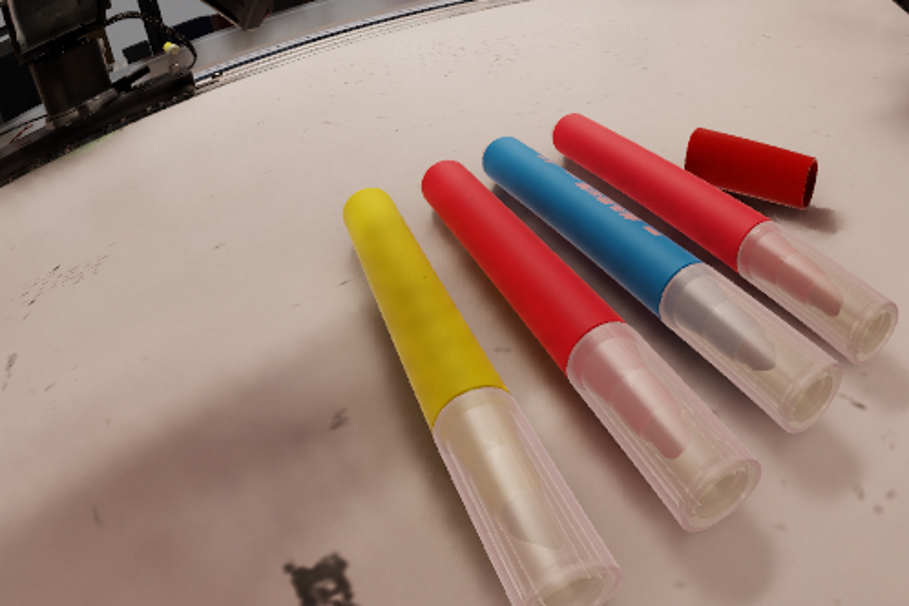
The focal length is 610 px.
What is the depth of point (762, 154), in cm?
15.5
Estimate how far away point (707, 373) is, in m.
0.11
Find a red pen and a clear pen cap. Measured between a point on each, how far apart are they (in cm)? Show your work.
Red pen: at (561, 294), depth: about 11.3 cm
Clear pen cap: at (745, 325), depth: about 9.9 cm
Gap across the image: about 3.2 cm
Depth gap = 11.3 - 9.9 = 1.4 cm
Total distance = sqrt(gap across the image^2 + depth gap^2) = sqrt(3.2^2 + 1.4^2) = 3.5 cm
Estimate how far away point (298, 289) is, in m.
0.16
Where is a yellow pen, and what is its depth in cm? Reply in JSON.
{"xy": [442, 338], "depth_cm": 10.7}
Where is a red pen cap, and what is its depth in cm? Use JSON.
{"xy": [721, 157], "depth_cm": 16.2}
